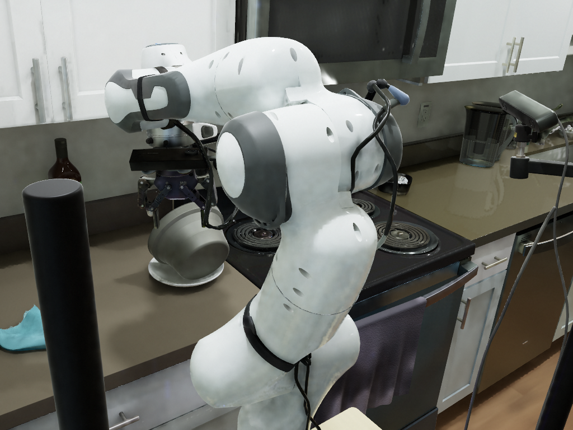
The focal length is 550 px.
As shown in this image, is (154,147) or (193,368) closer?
(193,368)

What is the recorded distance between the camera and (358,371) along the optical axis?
150.4 centimetres

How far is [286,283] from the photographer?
60.8 centimetres

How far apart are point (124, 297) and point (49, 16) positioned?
0.669m

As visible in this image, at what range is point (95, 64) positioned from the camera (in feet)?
3.889

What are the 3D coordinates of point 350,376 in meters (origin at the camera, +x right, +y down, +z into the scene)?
(0.174, 0.443, 1.503)

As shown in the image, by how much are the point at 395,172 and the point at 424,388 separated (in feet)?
5.206

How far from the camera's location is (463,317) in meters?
1.933

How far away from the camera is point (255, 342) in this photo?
0.681m

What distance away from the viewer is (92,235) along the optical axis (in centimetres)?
166.0

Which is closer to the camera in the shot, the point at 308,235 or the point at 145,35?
the point at 308,235

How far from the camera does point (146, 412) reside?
123.6cm

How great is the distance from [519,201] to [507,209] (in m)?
0.124

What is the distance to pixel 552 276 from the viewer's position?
235.7 cm

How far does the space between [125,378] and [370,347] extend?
2.171 ft

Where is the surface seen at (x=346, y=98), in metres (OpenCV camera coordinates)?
(0.068, -0.131, 0.616)

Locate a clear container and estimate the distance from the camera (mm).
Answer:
(475, 141), 2473 mm
